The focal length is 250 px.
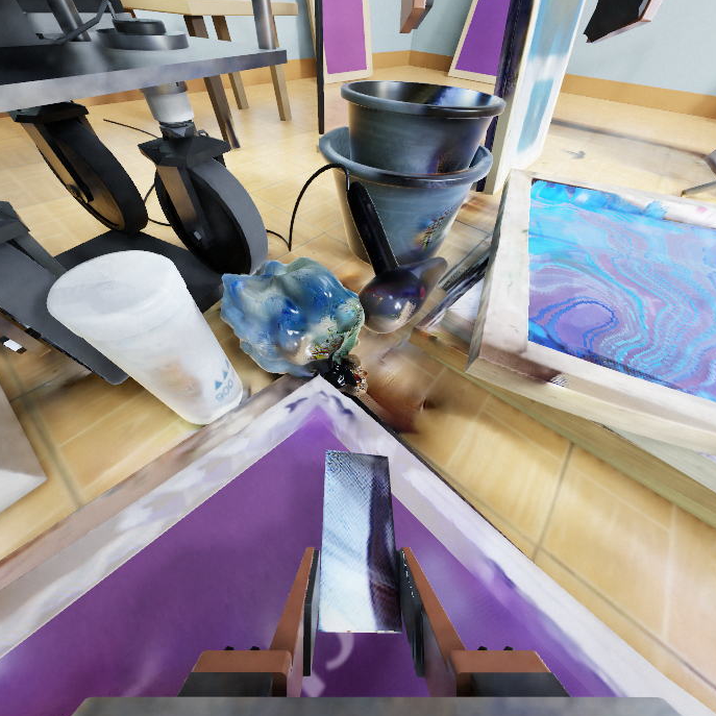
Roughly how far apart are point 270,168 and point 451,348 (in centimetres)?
90.3

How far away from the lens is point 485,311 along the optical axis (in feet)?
1.016

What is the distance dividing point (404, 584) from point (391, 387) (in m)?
0.279

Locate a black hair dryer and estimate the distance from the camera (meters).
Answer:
(384, 316), 0.381 meters

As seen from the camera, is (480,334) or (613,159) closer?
(480,334)

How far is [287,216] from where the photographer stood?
2.187ft

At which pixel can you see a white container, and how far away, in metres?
(204,375), 0.258 metres

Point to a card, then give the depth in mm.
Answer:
[347, 524], 144 mm

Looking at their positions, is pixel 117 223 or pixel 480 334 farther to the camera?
pixel 117 223

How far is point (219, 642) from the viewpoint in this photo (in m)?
0.183

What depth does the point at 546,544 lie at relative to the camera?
0.288m

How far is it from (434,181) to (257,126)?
1180 millimetres

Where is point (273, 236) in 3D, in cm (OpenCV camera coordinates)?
(-21.1, -29.7, 60.6)

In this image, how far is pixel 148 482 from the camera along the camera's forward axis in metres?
0.259

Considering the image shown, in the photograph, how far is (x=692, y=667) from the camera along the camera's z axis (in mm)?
243

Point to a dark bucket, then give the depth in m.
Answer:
(458, 126), 0.362 m

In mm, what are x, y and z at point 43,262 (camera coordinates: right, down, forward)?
(-313, -95, 231)

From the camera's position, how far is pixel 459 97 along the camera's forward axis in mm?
476

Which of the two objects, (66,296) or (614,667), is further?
(614,667)

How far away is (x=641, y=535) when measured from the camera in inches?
11.98

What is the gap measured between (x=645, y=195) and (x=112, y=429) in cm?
103.0
